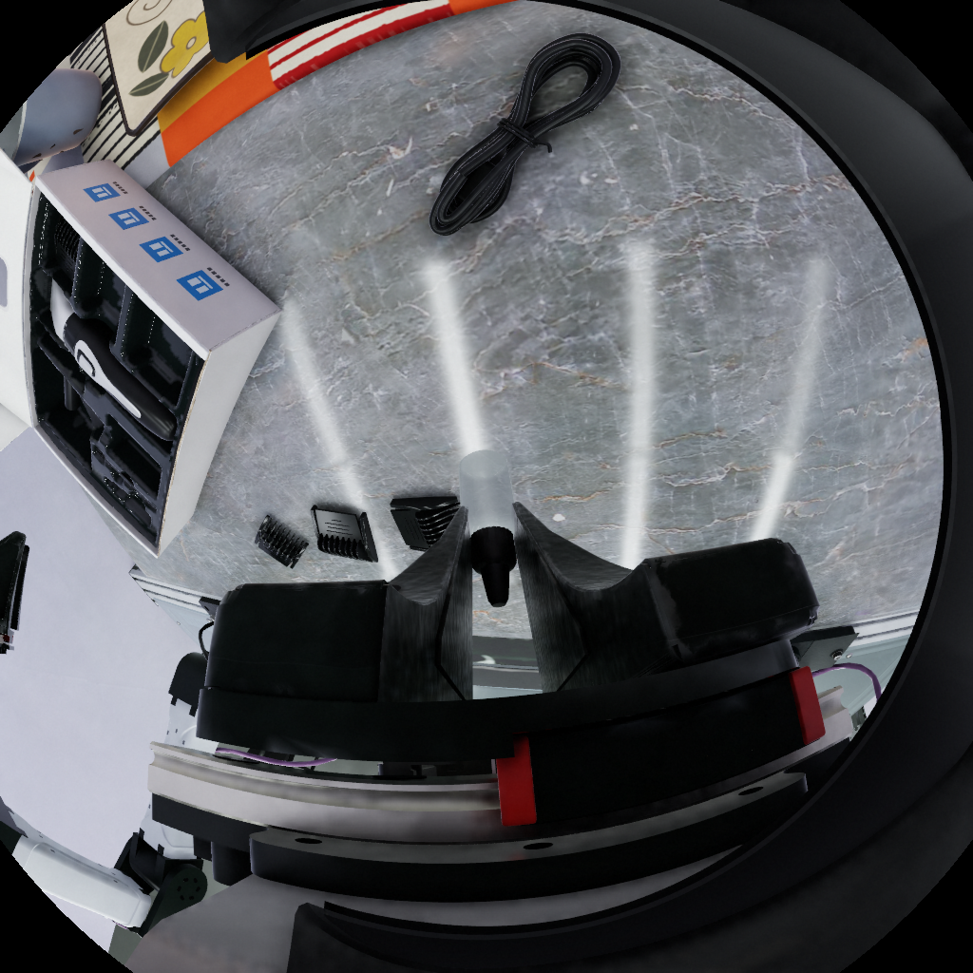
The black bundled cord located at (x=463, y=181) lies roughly 0.13 metres from the fingertips.
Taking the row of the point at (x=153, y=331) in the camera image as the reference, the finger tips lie below it.
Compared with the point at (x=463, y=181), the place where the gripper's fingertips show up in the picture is lower.
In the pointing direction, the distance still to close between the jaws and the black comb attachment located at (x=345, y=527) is 0.08 metres.
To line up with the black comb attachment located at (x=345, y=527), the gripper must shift left.
